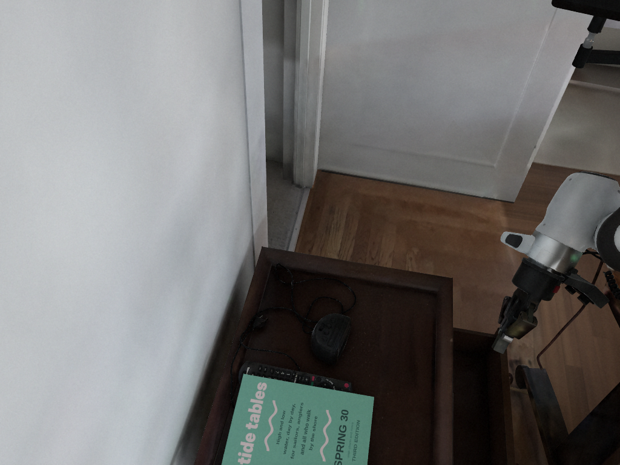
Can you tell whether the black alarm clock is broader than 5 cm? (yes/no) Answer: yes
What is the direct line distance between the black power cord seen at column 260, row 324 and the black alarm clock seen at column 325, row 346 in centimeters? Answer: 14.3 cm
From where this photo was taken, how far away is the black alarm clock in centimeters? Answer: 103.7 cm
